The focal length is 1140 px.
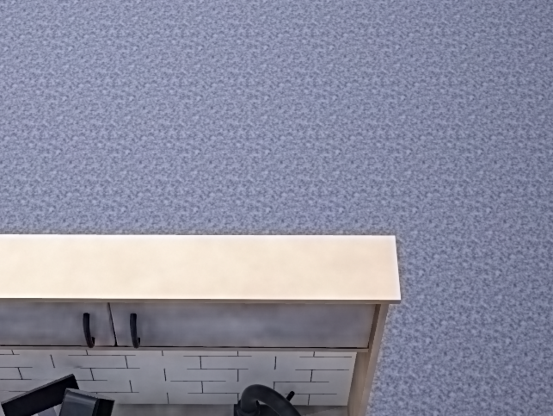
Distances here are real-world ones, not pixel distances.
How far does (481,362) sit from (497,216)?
36.0 cm

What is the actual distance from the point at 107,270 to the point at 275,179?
139.2cm

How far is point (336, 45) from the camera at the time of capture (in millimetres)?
2787

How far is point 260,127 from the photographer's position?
2.636 metres

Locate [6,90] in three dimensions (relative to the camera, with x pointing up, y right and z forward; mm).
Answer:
(281, -647, 2682)

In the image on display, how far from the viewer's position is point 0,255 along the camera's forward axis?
3.888ft

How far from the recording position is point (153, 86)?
106.29 inches

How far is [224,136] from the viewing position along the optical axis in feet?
8.592

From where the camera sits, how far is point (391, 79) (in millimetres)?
2728

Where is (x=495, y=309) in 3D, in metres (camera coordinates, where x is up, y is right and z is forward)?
(-0.209, 0.449, 2.379)

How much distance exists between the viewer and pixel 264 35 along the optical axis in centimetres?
280.0

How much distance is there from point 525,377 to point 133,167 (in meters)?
0.959

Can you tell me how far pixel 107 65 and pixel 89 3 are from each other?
22.1 centimetres

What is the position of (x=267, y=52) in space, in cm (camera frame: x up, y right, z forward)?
(37.7, -2.1, 276.8)

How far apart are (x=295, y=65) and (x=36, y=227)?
2.451 ft

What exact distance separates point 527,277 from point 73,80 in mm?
1143

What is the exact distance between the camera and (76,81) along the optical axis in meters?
2.704

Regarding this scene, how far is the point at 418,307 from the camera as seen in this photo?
237.7 centimetres
